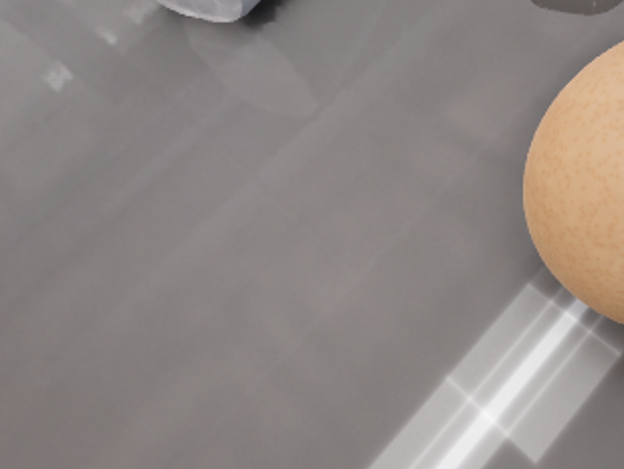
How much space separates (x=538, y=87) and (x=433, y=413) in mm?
100

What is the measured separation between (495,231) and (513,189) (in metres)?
0.014

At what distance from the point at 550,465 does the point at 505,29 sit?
13.4cm

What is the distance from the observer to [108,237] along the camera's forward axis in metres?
0.187

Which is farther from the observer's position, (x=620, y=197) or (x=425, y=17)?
(x=425, y=17)

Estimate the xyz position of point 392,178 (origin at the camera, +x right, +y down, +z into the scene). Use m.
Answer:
(0.027, -0.017, 0.141)

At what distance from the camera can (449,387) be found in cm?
10.5

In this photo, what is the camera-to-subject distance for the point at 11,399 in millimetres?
173

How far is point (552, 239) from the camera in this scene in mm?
71

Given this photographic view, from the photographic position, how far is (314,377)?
0.411ft

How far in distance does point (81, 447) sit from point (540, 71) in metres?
0.168

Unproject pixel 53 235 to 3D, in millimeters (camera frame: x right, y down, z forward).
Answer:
(-77, 1, 200)

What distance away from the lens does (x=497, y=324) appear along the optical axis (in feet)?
0.345

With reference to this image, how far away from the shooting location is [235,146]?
17.9 centimetres

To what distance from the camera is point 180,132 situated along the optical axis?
0.195 metres

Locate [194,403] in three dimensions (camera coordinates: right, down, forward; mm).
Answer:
(-26, 45, 140)

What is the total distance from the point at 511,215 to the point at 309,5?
0.127 meters

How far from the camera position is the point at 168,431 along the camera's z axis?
0.140m

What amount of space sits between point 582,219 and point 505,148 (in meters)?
0.069
